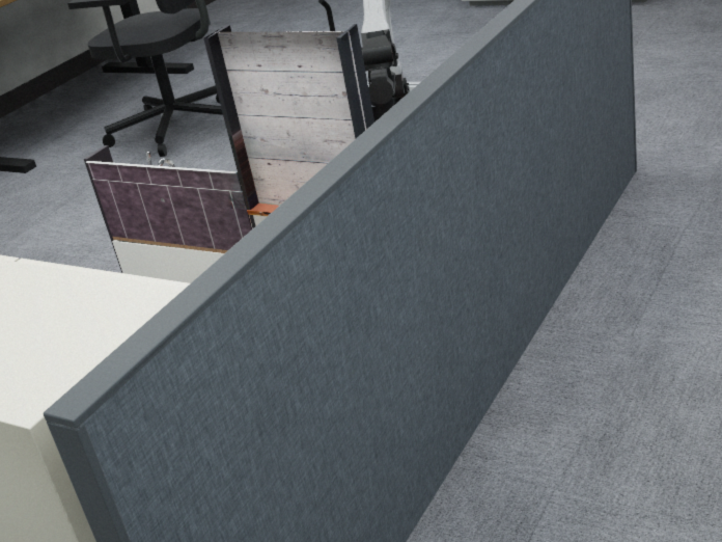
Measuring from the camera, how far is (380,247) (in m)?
1.882

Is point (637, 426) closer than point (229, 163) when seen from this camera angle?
Yes

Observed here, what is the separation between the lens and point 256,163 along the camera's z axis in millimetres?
2328

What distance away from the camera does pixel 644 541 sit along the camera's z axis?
6.634ft

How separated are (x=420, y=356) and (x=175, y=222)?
30.92 inches

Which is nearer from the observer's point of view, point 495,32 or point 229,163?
point 495,32

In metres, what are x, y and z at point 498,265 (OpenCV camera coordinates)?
(0.333, -0.014, 2.419)

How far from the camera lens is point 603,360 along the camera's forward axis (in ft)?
8.395

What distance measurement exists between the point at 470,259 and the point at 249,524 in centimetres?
90.2

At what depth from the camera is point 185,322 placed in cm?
139.8

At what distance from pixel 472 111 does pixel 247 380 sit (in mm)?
920

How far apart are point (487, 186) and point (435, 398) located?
0.505 m

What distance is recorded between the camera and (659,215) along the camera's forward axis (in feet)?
10.344

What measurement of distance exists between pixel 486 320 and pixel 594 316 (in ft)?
1.601

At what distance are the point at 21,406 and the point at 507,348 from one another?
4.438 feet

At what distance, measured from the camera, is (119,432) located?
1.310 m

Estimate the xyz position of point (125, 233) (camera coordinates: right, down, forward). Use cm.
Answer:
(-62.2, -10.0, 262.8)

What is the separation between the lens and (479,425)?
2.422 meters

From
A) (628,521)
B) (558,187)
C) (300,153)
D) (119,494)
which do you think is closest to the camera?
(119,494)

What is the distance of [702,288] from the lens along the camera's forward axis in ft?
9.072

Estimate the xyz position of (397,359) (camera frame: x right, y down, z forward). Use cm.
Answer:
(7.4, 17.8, 200.0)

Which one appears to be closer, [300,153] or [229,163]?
[300,153]

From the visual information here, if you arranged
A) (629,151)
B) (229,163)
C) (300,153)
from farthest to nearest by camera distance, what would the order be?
(229,163)
(629,151)
(300,153)
